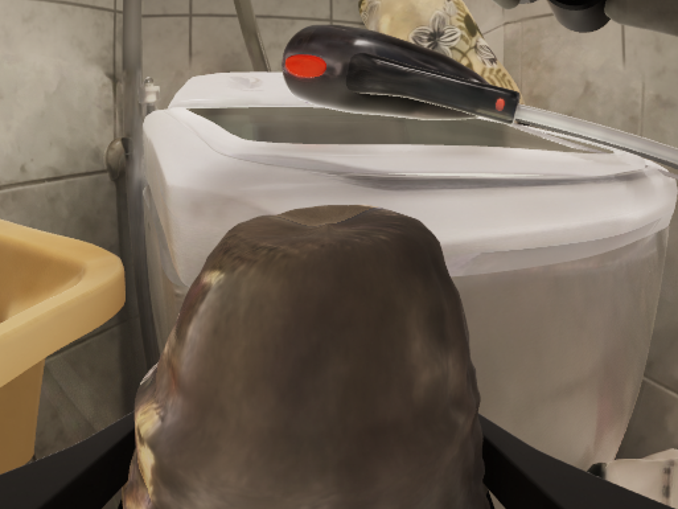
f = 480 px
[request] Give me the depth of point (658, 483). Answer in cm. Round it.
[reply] 43 cm.
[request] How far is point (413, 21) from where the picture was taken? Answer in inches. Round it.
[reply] 34 in from the camera.
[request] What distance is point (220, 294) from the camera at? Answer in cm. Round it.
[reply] Approximately 7 cm.
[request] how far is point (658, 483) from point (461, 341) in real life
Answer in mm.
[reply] Just about 559 mm.
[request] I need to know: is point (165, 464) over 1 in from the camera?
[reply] Yes
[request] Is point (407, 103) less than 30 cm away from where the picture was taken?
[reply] No
